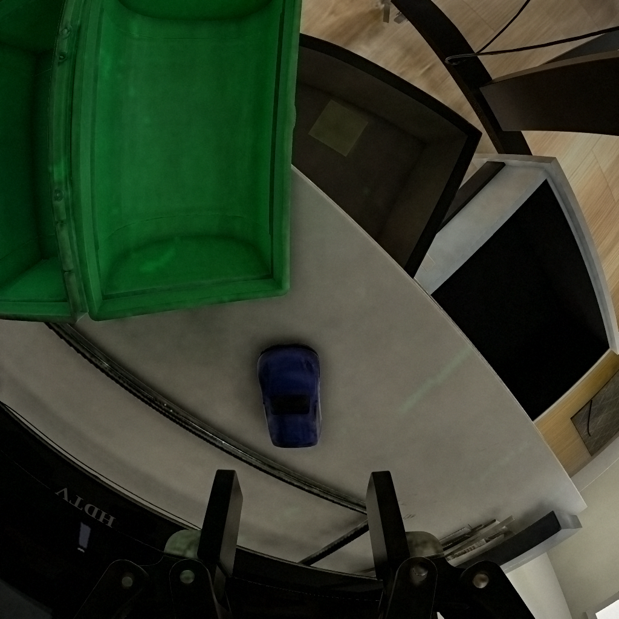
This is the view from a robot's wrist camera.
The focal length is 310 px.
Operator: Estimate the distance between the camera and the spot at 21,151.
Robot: approx. 0.101 meters
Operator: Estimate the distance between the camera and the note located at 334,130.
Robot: approx. 0.291 meters
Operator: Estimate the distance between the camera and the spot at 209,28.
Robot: approx. 0.092 meters
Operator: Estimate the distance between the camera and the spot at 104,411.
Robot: approx. 0.194 meters
